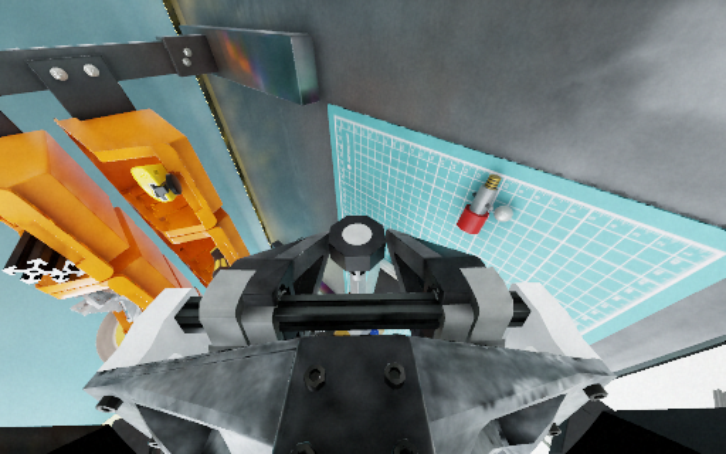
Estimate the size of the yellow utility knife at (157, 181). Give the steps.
True span ~ 3.9 cm
Opposite edges: (142, 166), (174, 197)
Span in the image = sqrt((174 - 142)**2 + (197 - 166)**2) = 45 px
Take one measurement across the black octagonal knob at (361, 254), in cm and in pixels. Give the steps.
True span ~ 3.6 cm
Opposite edges: (330, 254), (384, 254)
Span in the image = 384 - 330 = 54 px
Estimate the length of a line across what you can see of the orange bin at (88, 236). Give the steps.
True span ~ 17.4 cm
Opposite edges: (15, 134), (94, 283)
Span in the image = sqrt((94 - 15)**2 + (283 - 134)**2) = 169 px
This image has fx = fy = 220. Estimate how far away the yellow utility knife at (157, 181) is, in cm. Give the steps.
Depth = focal length * true span / span in the image = 220 * 3.9 / 45 = 19.1 cm
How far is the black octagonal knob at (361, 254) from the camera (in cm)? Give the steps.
Depth = focal length * true span / span in the image = 220 * 3.6 / 54 = 14.7 cm
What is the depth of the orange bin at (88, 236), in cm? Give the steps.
Depth = focal length * true span / span in the image = 220 * 17.4 / 169 = 22.7 cm
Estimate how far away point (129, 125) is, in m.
0.251
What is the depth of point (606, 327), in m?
0.161
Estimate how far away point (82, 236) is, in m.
0.206
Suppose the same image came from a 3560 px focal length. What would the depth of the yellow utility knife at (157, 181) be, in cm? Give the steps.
Depth = focal length * true span / span in the image = 3560 * 3.9 / 45 = 308.5 cm
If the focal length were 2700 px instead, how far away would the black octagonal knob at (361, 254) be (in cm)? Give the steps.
Depth = focal length * true span / span in the image = 2700 * 3.6 / 54 = 180.0 cm
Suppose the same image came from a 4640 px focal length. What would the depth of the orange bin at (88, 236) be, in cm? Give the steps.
Depth = focal length * true span / span in the image = 4640 * 17.4 / 169 = 477.7 cm
